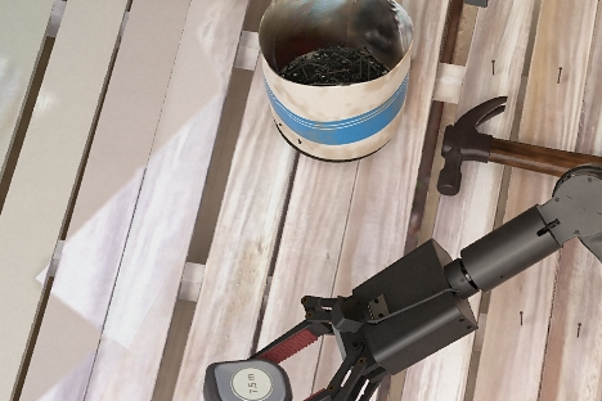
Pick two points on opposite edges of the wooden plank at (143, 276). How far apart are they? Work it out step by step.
Physical size ≈ 7.2 cm
Edges: (119, 270), (181, 286)
Apparent size = √((181 − 119)² + (286 − 270)²) = 64 px
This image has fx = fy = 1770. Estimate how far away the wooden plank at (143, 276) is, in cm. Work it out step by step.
Depth = focal length × physical size ÷ apparent size = 1770 × 7.2 ÷ 64 = 199.1 cm
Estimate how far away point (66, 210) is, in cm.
201.6
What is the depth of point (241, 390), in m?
1.672
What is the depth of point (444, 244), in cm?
200.6
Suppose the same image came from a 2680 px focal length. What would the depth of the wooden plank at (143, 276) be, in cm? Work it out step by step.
Depth = focal length × physical size ÷ apparent size = 2680 × 7.2 ÷ 64 = 301.5 cm
